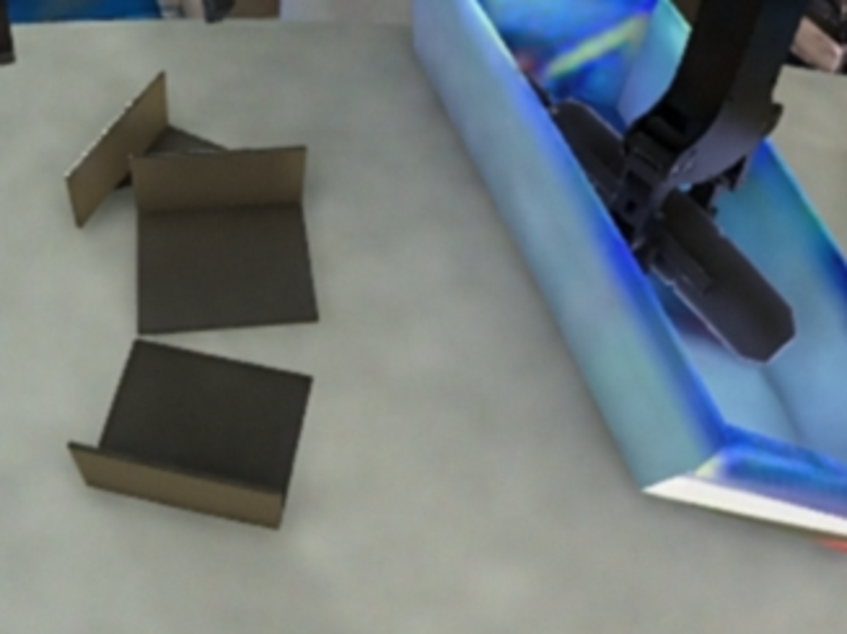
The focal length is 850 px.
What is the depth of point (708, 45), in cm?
30.0
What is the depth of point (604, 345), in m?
0.36
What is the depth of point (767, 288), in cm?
36.0
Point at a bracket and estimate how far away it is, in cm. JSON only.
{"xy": [247, 270], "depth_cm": 37.6}
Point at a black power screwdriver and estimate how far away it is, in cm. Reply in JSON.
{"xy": [716, 296], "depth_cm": 36.2}
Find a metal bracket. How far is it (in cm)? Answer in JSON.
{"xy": [190, 417], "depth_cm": 33.6}
